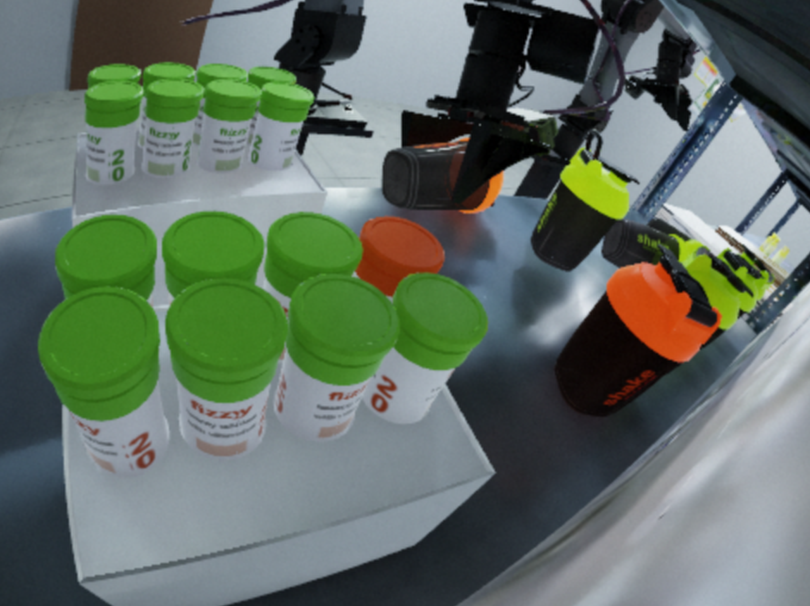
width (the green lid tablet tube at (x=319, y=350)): 2.7 cm.
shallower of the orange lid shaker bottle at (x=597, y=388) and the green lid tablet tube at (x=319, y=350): The green lid tablet tube.
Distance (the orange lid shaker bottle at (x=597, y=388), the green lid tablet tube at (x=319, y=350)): 25.8 cm.
